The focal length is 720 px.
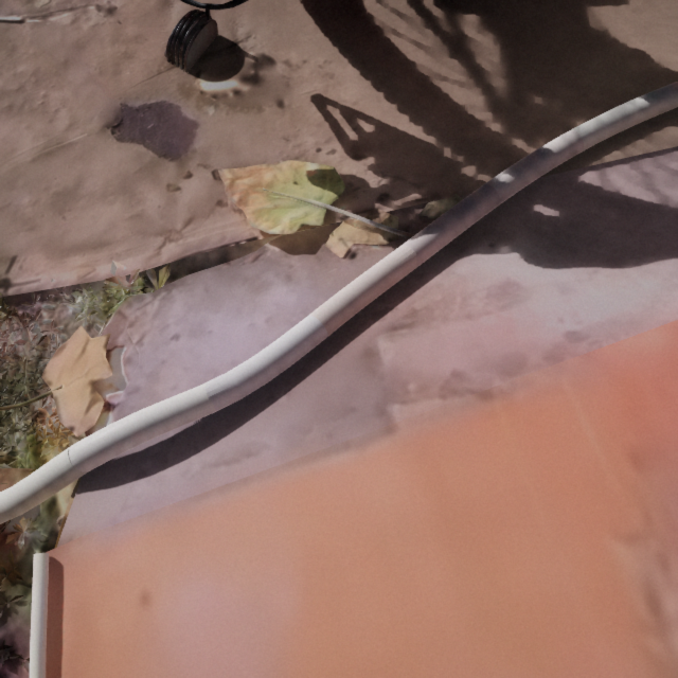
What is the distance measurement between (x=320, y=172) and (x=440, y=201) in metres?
0.152

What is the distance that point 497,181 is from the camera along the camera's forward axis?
2.556ft

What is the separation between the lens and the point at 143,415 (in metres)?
0.633

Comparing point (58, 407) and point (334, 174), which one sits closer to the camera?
point (58, 407)

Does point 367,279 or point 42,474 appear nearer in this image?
point 42,474

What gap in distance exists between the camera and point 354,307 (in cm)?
70.7

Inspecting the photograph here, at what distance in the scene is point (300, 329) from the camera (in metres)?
0.686

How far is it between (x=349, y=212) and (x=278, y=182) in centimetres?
11.0

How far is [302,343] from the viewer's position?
0.682 m

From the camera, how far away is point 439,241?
0.747 m

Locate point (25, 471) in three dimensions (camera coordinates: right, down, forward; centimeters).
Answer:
(-33.7, 14.3, 76.9)

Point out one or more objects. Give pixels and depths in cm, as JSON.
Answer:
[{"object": "white hose", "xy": [12, 501], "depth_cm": 66.0}, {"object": "dark ribbed cylinder", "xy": [190, 25], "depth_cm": 93.0}, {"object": "large yellow leaf", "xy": [284, 209], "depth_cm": 82.9}, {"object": "dry leaf", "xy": [76, 406], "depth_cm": 71.6}]

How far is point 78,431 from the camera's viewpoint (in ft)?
2.258

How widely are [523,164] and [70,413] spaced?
54.7cm

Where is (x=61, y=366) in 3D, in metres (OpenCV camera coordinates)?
(-0.294, 0.029, 0.758)

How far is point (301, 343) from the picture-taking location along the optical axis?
681 millimetres

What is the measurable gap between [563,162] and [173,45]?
0.520m

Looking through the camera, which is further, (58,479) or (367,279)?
(367,279)
